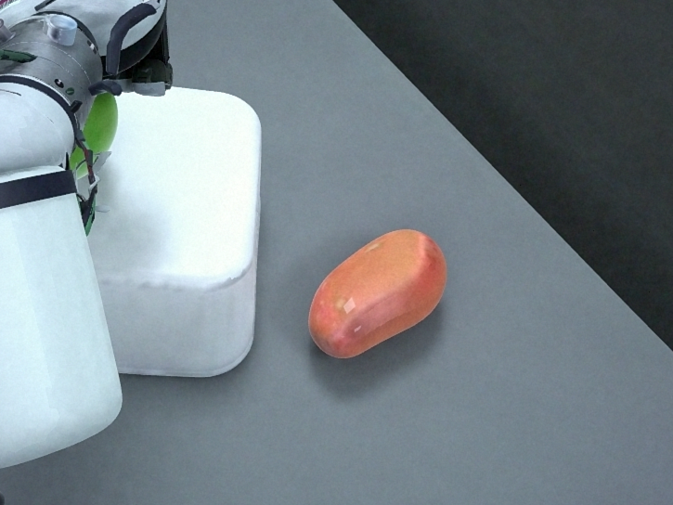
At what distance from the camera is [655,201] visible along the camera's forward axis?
128.5 cm

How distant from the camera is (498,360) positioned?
1019 mm

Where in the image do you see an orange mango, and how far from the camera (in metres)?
[367, 299], 0.964 metres

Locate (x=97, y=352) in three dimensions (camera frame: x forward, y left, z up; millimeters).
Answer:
(402, 69, -29)

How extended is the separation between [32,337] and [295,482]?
22.35 inches

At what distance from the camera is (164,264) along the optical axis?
912mm

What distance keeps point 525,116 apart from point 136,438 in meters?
0.620

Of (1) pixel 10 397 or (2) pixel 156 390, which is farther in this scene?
(2) pixel 156 390

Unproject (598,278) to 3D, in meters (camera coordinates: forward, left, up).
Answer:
(1.081, -0.204, -0.021)

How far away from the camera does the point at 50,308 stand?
38.9 cm

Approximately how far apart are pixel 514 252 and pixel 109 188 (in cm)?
33.0

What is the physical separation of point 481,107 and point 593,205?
0.171 meters

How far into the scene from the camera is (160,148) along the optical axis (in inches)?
38.30

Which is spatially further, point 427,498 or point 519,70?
point 519,70

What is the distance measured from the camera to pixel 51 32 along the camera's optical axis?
2.345 feet

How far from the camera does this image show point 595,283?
107.7cm

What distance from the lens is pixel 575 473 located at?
0.968 m

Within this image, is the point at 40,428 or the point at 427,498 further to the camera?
the point at 427,498
